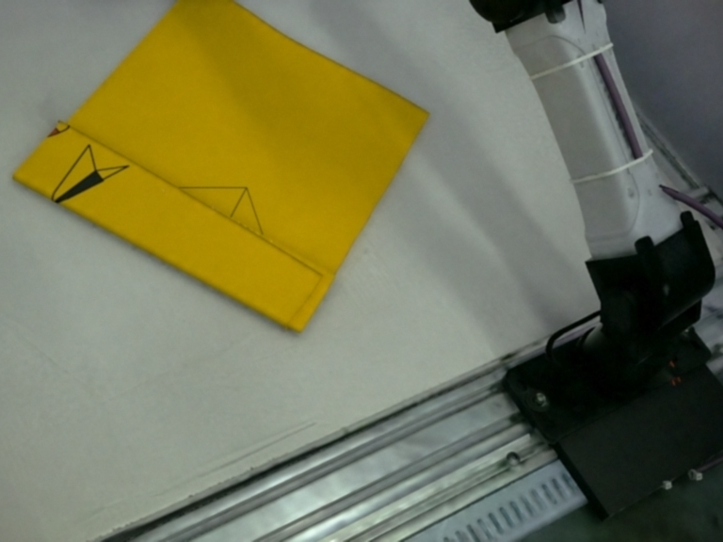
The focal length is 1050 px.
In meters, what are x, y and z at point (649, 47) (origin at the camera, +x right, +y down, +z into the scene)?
(0.321, -0.250, 1.188)

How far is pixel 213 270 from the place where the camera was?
34.08 inches

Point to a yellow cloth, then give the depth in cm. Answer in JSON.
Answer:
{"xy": [193, 155], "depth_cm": 93.8}

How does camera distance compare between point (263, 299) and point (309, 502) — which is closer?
point (309, 502)

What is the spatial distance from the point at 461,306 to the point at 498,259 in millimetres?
70

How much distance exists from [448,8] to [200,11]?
0.278 m

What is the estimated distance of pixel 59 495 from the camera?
2.428 ft

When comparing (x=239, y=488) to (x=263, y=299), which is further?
(x=263, y=299)

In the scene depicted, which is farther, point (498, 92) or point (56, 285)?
point (498, 92)

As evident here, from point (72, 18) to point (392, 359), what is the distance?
45.4 cm

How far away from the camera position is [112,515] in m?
0.743

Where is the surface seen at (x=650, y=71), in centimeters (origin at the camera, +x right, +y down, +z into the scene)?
(32.5, -22.5, 119.6)

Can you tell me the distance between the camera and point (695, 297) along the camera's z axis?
2.725ft

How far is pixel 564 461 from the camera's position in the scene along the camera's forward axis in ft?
2.843

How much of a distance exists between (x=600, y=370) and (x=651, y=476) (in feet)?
0.312

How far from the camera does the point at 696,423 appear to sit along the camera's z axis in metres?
0.913

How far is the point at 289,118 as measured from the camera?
3.258 ft

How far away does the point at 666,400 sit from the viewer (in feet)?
3.014
